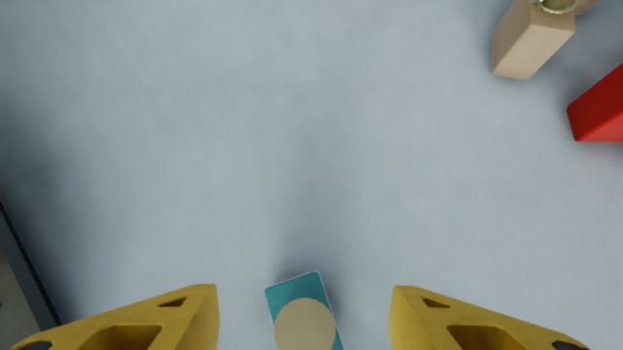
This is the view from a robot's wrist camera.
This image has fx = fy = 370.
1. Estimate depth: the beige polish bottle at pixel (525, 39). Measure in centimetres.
About 18.0 cm
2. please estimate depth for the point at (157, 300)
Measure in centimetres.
About 7.5 cm
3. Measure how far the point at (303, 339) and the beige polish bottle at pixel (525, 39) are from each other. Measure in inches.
About 7.0 in
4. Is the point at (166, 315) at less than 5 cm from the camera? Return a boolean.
False
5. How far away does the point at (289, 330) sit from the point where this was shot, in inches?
About 3.4 in
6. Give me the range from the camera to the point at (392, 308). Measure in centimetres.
About 9.0 cm
